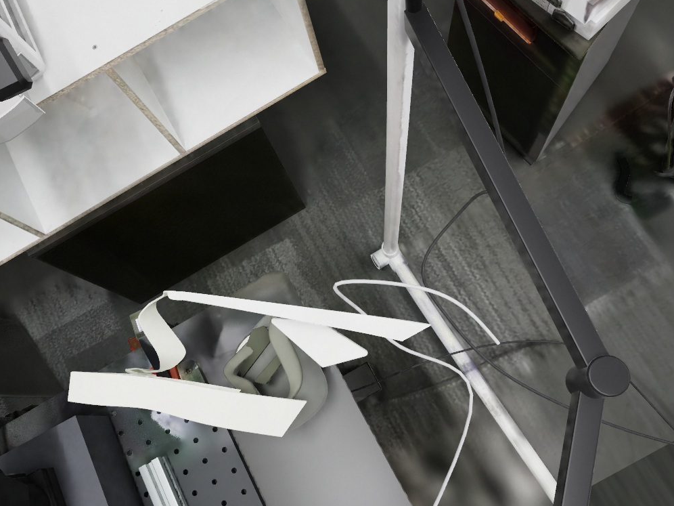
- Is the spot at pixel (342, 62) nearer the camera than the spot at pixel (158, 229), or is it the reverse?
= spot at pixel (158, 229)
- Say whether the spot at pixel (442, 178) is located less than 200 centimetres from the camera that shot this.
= yes
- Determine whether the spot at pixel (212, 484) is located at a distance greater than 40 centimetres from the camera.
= yes
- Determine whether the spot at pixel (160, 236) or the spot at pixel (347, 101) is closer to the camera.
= spot at pixel (160, 236)
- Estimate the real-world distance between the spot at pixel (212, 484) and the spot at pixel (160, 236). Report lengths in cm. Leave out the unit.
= 75
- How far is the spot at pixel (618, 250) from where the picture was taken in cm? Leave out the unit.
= 149
